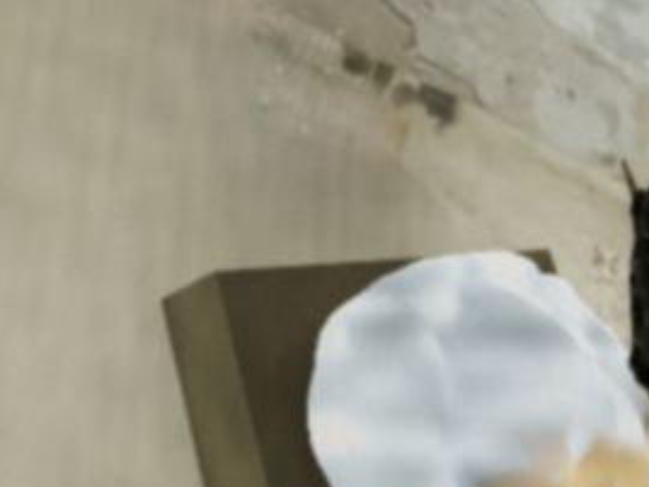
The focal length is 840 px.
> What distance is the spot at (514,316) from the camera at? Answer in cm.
33.7
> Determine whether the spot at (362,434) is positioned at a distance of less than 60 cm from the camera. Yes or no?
Yes
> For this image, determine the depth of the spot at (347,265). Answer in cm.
39.4
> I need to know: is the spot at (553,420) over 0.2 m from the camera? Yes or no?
Yes
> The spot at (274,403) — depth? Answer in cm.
36.5
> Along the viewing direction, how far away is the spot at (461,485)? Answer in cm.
33.4
